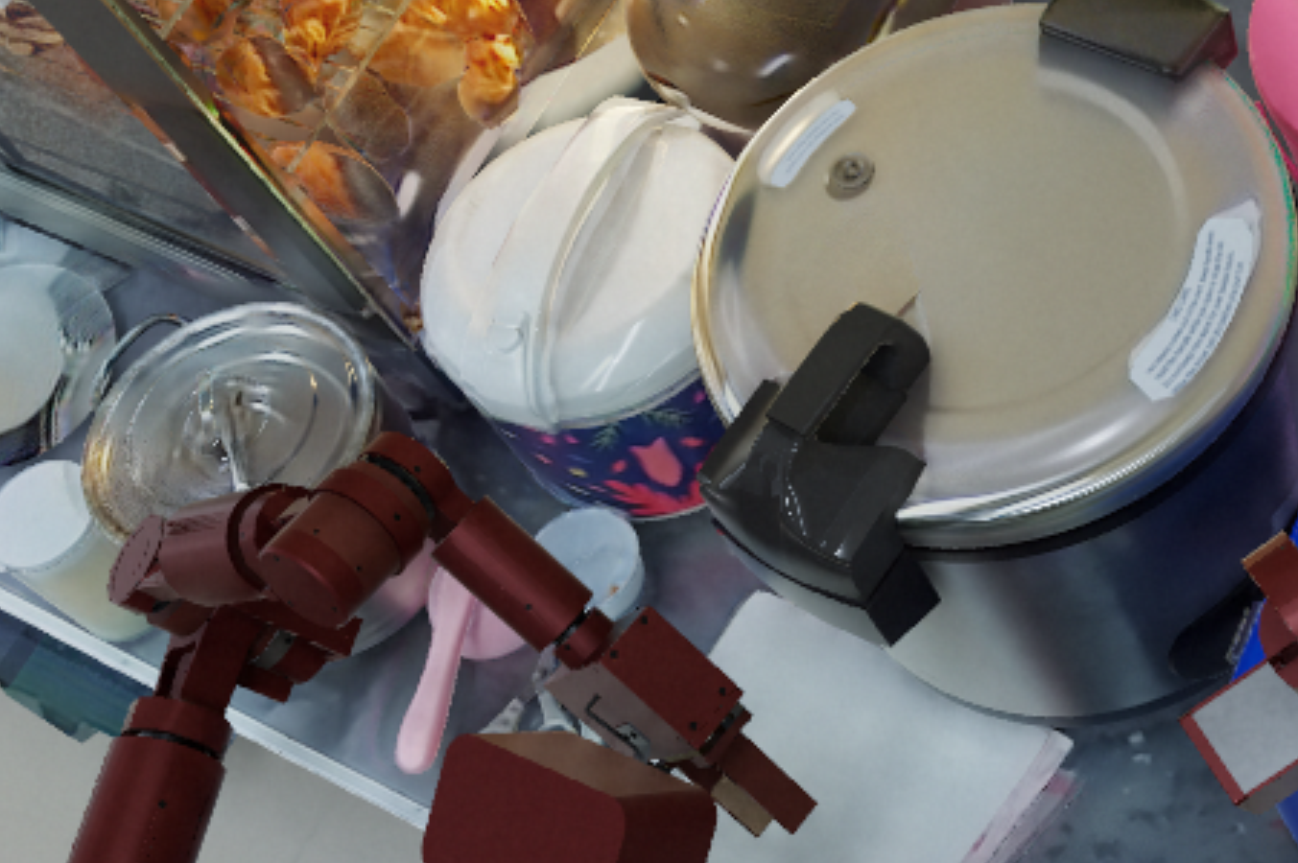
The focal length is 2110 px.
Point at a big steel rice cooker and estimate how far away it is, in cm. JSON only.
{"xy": [1072, 257], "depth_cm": 125.8}
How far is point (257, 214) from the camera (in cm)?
148.0
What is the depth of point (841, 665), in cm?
155.2
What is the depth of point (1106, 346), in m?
1.22
